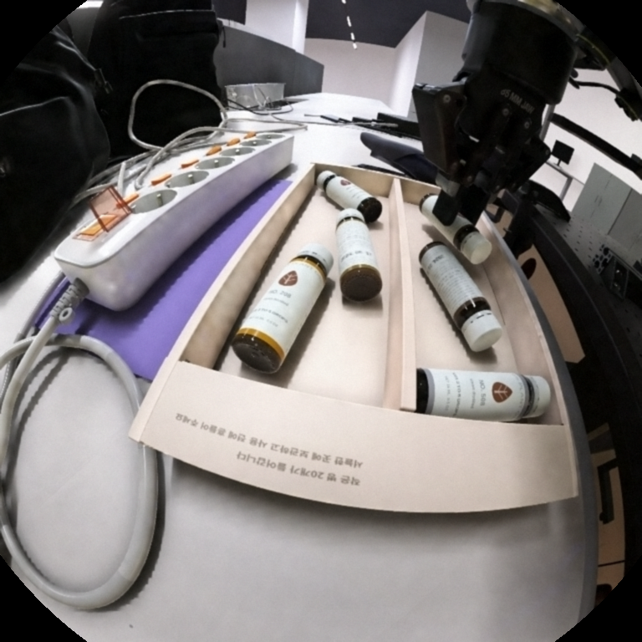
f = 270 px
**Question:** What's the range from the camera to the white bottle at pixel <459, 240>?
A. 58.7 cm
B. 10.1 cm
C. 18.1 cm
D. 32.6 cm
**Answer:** C.

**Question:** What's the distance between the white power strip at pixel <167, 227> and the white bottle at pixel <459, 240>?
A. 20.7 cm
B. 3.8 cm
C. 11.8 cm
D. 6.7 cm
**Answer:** A.

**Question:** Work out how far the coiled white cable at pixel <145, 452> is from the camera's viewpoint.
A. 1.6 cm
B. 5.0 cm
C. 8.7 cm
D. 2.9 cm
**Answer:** C.

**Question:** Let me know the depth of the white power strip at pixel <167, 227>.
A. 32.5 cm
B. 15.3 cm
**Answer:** B.

